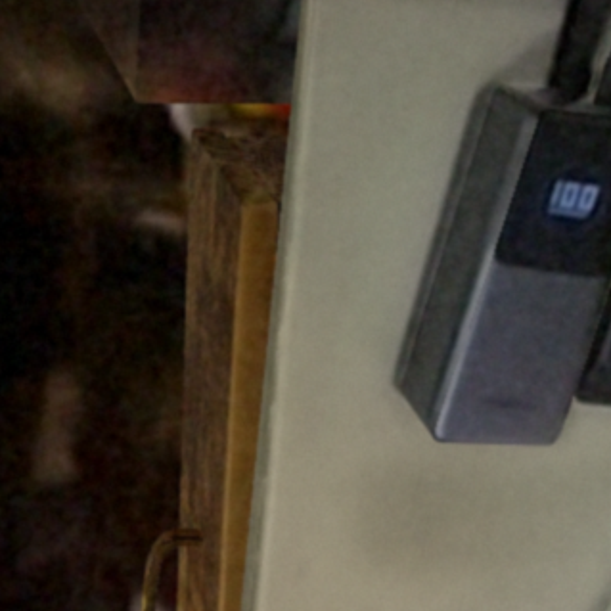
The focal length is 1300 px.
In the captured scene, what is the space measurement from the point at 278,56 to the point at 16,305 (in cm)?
64.6

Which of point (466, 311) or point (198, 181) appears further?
point (198, 181)

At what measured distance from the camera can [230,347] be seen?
1.900ft

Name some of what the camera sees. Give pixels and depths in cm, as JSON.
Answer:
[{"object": "grey power bank", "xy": [562, 146], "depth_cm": 45.7}]

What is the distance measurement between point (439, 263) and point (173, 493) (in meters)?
0.926

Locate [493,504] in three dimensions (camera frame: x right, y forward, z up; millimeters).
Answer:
(80, 566, -86)

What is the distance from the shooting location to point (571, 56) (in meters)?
0.483

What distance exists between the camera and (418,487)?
55.3cm

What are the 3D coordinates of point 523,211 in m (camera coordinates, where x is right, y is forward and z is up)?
(0.076, 0.464, 0.033)

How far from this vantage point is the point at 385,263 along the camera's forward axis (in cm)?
50.7

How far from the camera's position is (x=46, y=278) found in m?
1.257

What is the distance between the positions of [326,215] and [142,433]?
0.894m

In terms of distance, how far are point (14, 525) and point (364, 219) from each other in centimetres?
95.6

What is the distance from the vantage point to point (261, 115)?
125.0 centimetres

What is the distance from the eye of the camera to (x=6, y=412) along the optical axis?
1.301 m

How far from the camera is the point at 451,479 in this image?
555 mm

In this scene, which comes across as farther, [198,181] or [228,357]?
[198,181]
